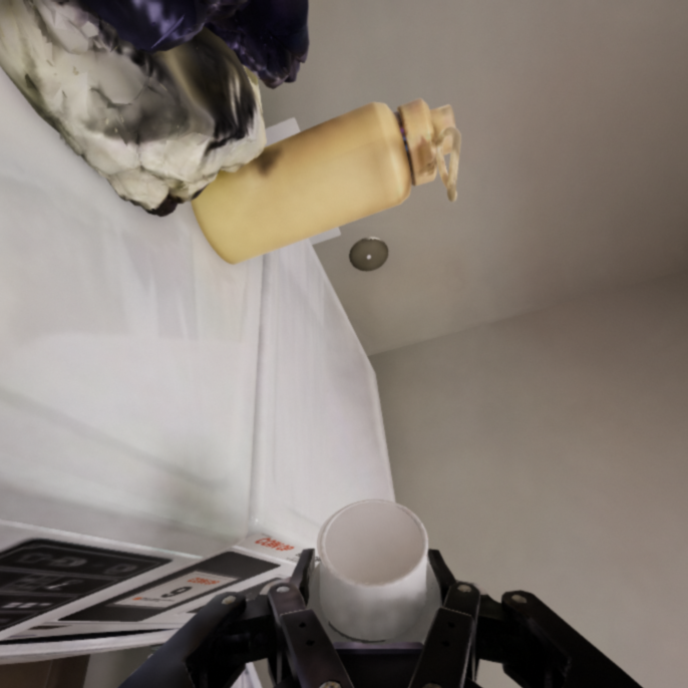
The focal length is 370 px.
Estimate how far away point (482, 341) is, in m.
1.275
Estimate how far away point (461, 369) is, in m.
1.246
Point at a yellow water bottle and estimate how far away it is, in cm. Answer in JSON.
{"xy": [256, 199], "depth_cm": 35.0}
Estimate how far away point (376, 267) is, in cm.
105.0
